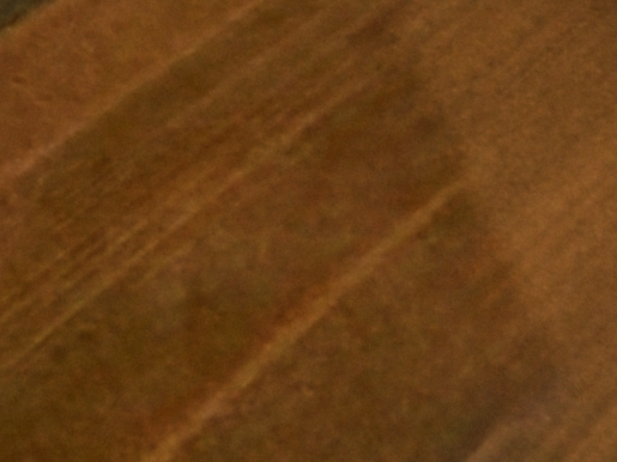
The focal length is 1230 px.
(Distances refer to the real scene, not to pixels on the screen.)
what is distance between pixel 484,348 and pixel 555,189 6.6 in.
what is distance between pixel 119,72 and pixel 320,273 10.3 in.
what is distance between pixel 67,388 and pixel 295,407 6.5 in.
Pixel 119,72 and pixel 295,407: which one is nearer to the camera? Pixel 295,407.
How far is pixel 394,341 from where the picture was taken? 36.5 in.
Find the distance between pixel 555,189 and the camera. 39.8 in.
Tell me if pixel 320,273 is beyond 20 in from the camera. Yep.
Estimate the distance between the camera and pixel 67,388. 35.5 in.
